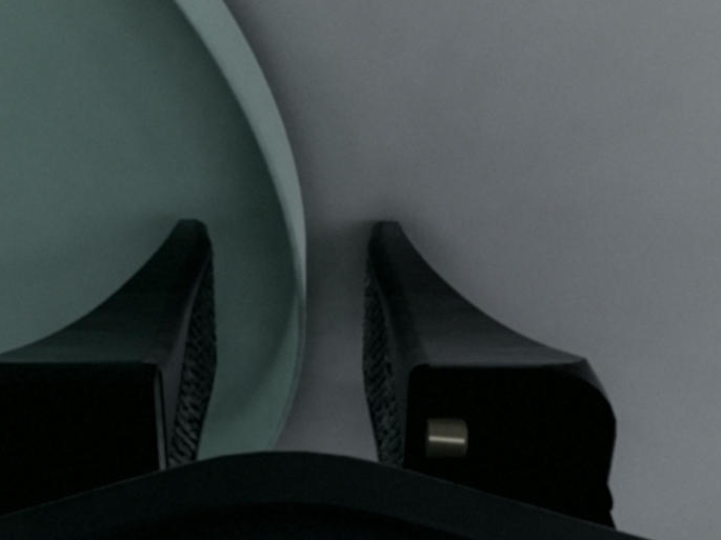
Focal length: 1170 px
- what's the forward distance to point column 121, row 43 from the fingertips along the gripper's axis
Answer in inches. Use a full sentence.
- Ignoring sideways offset, point column 121, row 43 is ahead of the fingertips along the gripper's pointing direction by 0.5 inches.
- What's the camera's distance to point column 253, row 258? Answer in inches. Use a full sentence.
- The z-distance from the camera to point column 253, row 258 is 8.5 inches.
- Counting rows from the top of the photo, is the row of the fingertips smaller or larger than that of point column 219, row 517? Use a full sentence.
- The row number is smaller for the fingertips.
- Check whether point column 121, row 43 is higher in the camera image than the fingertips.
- Yes.
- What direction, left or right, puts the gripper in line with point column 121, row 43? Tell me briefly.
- Point column 121, row 43 lies to the gripper's left.
